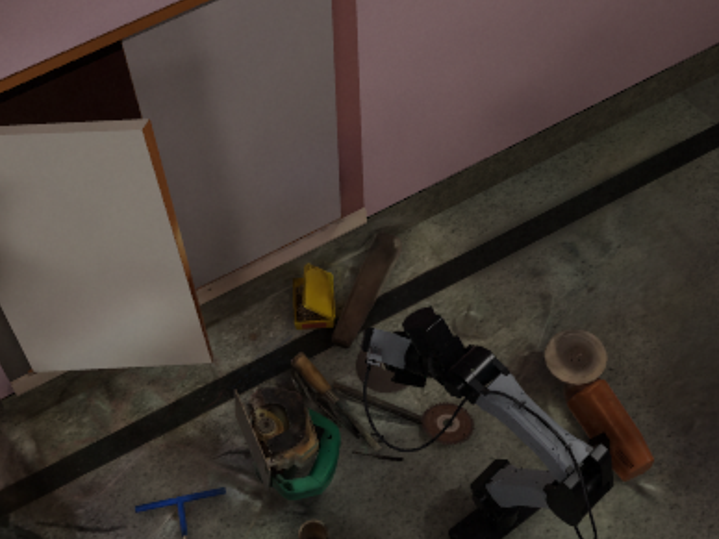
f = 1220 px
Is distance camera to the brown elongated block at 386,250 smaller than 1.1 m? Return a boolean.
False
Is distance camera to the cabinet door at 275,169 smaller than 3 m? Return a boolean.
True
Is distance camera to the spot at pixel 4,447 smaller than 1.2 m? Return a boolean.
False
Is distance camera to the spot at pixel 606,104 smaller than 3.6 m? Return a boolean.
True
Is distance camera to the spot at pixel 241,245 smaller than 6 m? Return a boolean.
True
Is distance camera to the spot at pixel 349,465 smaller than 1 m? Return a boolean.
False
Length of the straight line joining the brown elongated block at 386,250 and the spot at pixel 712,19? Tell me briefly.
Roughly 0.88 m.
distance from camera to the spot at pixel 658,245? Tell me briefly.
Roughly 2.63 m.
